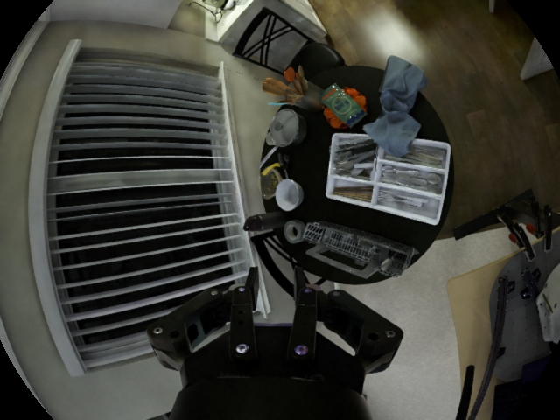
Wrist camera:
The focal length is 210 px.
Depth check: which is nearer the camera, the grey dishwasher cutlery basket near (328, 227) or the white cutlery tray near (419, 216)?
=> The white cutlery tray is closer.
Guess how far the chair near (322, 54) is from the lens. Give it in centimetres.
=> Roughly 116.8 centimetres.
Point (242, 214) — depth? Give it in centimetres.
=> That's 125.7 centimetres.
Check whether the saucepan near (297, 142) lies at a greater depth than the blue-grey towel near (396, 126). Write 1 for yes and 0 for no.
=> 1
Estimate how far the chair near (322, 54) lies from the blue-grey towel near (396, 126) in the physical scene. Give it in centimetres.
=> Estimated: 91.9 centimetres.
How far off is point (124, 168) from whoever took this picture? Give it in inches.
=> Roughly 37.2 inches.
